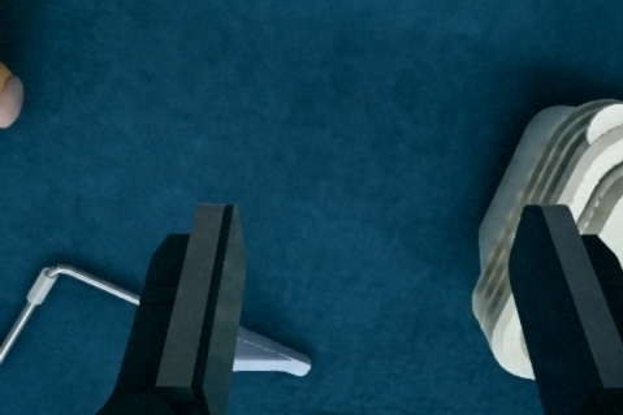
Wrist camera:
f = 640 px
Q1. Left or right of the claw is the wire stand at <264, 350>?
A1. left

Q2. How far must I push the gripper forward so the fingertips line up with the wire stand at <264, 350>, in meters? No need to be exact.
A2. 0.10 metres

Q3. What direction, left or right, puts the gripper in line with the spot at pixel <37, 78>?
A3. left

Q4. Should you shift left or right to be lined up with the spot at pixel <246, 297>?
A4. left

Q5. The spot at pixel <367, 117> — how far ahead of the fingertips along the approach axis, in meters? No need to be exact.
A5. 0.16 metres

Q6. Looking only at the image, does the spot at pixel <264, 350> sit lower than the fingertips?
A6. yes

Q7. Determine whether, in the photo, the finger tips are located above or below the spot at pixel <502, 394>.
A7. above

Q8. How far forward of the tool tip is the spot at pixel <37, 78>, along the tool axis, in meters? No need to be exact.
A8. 0.15 metres

